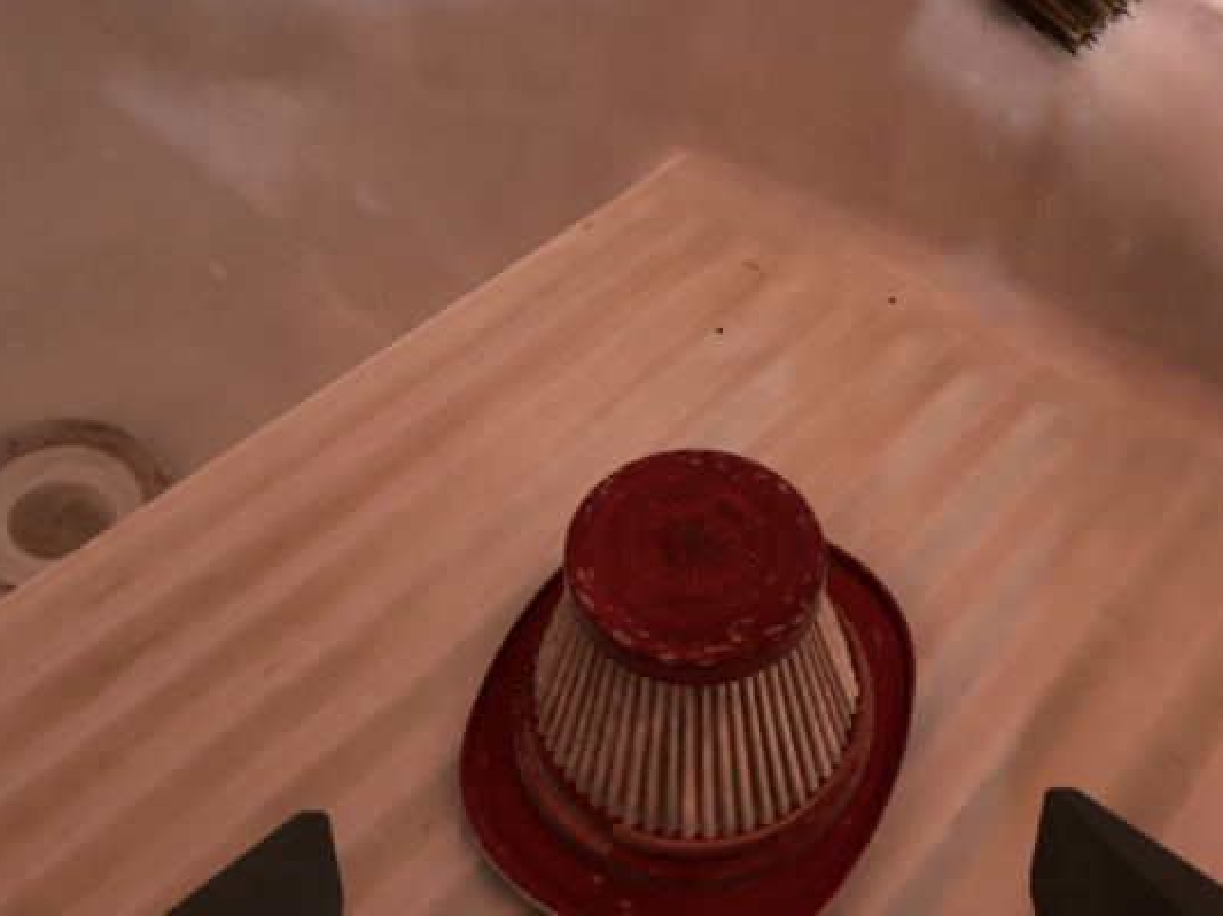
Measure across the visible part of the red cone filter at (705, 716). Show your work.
Actual size ≈ 9.3 cm
Endpoints: (521, 613), (883, 816)
Size in the image = √((883 − 521)² + (816 − 613)²) = 415 px
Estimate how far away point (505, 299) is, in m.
0.33
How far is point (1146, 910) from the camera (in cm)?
8.3
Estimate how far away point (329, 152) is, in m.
0.45
